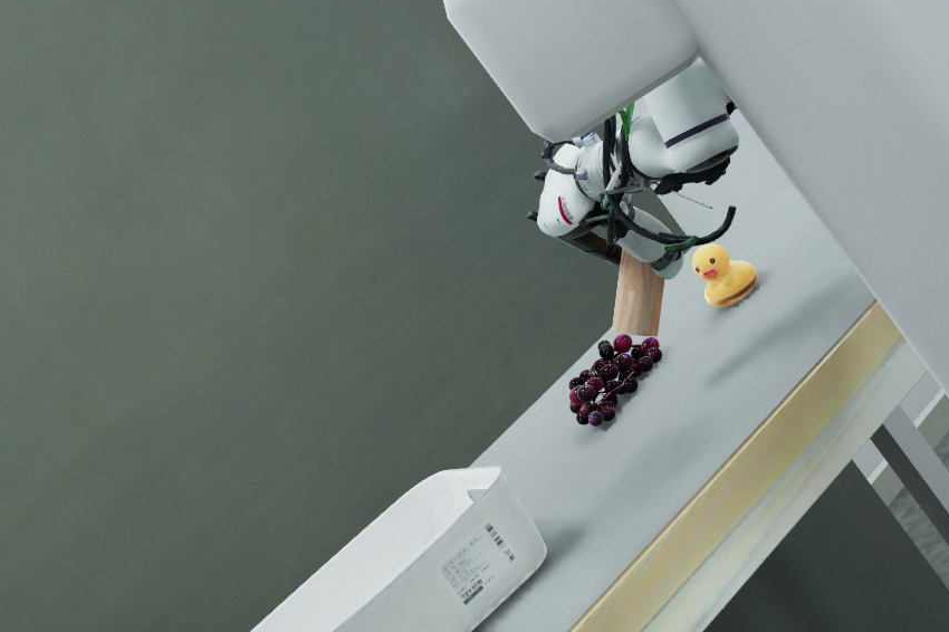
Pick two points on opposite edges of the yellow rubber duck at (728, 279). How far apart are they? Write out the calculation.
Actual size ≈ 6.8 cm
Edge pixels: (713, 243), (737, 301)
Size in pixels = √((737 - 713)² + (301 - 243)²) = 63 px
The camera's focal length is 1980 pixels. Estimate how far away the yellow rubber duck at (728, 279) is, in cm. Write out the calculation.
Depth = focal length · actual size / size in pixels = 1980 · 6.8 / 63 = 213.7 cm
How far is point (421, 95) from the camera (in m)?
2.610
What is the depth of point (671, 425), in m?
1.916
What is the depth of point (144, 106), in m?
2.407
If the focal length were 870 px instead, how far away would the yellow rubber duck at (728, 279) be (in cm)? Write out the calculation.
Depth = focal length · actual size / size in pixels = 870 · 6.8 / 63 = 93.9 cm
